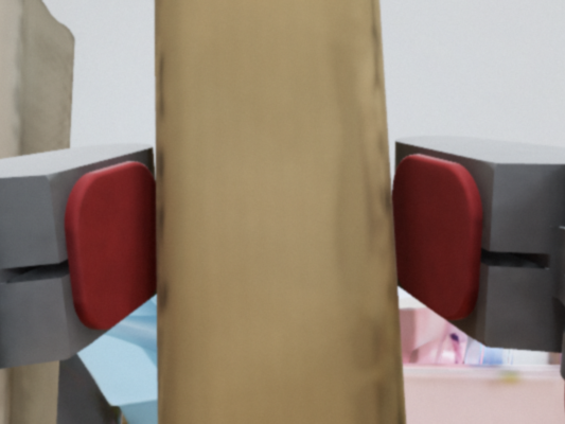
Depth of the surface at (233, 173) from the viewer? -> 4.7 inches.
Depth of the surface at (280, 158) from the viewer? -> 4.7 inches.
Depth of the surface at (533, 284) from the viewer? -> 4.0 inches.
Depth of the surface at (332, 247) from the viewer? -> 4.6 inches.
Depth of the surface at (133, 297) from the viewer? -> 4.8 inches.
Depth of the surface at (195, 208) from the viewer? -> 4.7 inches.
